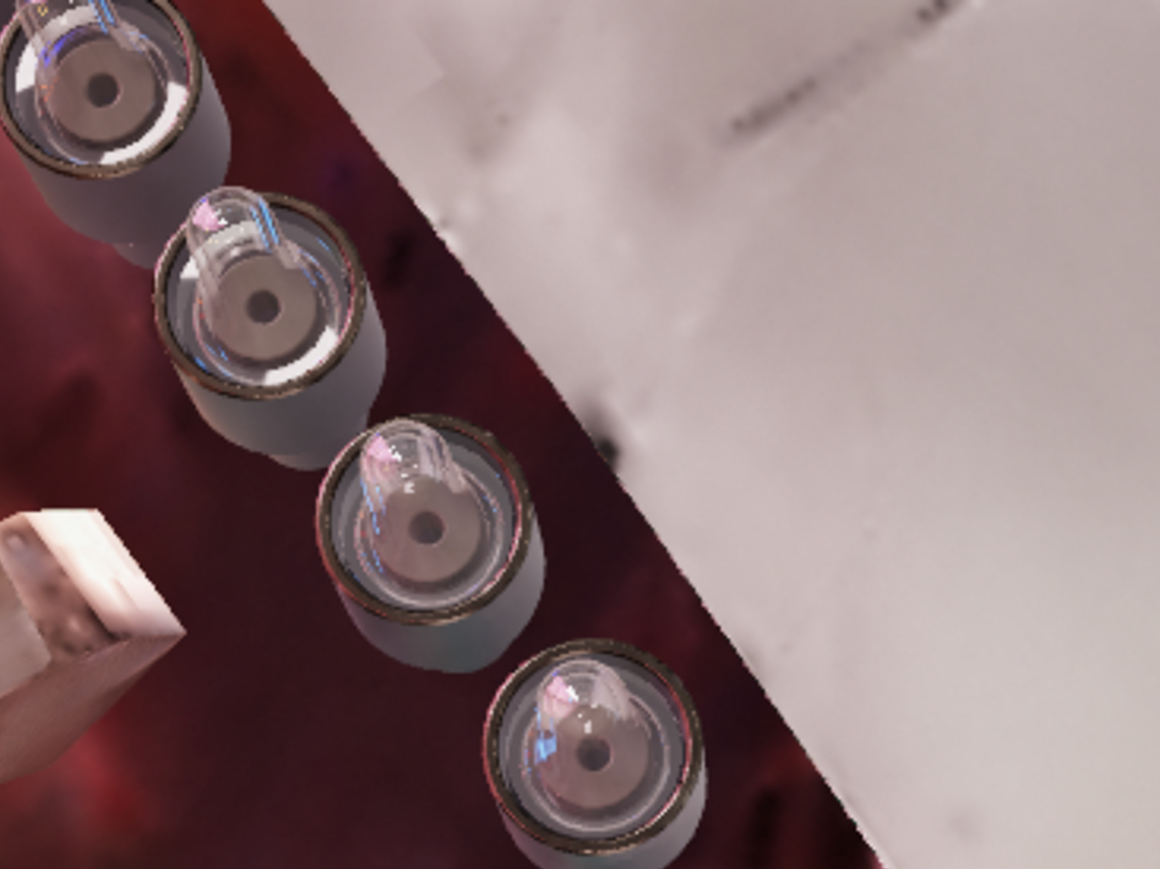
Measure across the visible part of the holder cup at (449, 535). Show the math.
Physical span ≈ 3.8 cm
Opposite edges: (338, 591), (530, 495)
Span in pixels = √((530 − 338)² + (591 − 495)²) = 215 px
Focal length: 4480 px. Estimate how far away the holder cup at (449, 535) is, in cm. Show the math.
Depth = focal length × physical span / span in pixels = 4480 × 3.8 / 215 = 79.2 cm
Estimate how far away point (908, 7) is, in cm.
87.2
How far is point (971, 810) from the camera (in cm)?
84.8
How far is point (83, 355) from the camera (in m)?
0.912
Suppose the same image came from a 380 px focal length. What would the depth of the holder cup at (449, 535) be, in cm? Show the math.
Depth = focal length × physical span / span in pixels = 380 × 3.8 / 215 = 6.7 cm
